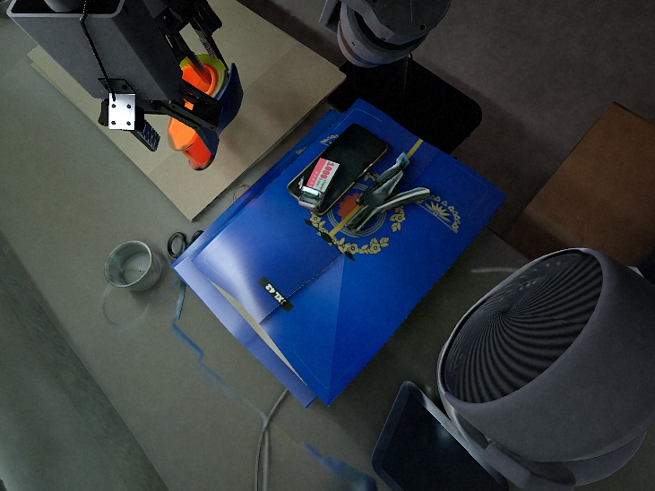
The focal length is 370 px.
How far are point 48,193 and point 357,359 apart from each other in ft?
2.203

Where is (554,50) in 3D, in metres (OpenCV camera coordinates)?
(0.964, -0.828, 1.562)

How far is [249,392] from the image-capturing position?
55.3 cm

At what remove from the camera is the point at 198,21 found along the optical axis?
52.0 cm

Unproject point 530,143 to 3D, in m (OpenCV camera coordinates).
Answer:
(0.794, -0.398, 1.437)

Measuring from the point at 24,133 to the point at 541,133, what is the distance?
1.630 meters

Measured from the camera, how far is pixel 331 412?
0.530 meters

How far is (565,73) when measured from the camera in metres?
1.518

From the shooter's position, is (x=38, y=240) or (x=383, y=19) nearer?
(x=383, y=19)

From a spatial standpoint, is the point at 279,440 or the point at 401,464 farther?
the point at 279,440

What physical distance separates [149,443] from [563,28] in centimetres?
206.6

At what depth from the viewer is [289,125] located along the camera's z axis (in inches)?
27.02

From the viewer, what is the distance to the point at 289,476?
51.0 cm

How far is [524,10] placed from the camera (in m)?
1.650

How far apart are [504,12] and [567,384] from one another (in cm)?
192.5

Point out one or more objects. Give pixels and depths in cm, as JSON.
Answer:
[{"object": "black phone", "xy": [358, 155], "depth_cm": 57.5}, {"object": "small cup", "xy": [120, 267], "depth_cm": 62.5}, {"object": "dark grey fan", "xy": [545, 378], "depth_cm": 25.4}, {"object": "blue cover", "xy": [262, 265], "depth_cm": 52.0}]

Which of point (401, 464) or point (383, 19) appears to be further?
point (401, 464)

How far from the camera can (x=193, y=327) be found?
23.51 inches
